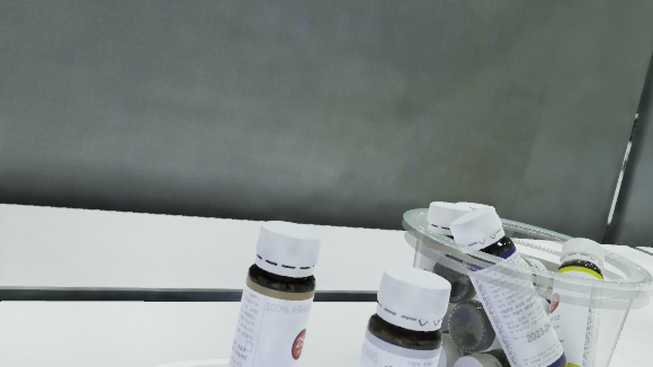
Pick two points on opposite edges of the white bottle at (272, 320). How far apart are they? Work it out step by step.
Actual size ≈ 2.4 cm
Opposite edges: (238, 314), (307, 328)
Apparent size = √((307 − 238)² + (328 − 314)²) = 70 px
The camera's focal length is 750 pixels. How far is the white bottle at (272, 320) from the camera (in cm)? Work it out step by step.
Distance = focal length × actual size ÷ apparent size = 750 × 2.4 ÷ 70 = 25.7 cm
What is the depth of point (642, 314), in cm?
57.4
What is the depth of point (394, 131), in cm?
69.4
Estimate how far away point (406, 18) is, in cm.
67.3
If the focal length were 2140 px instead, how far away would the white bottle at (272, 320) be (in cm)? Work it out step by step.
Distance = focal length × actual size ÷ apparent size = 2140 × 2.4 ÷ 70 = 73.4 cm
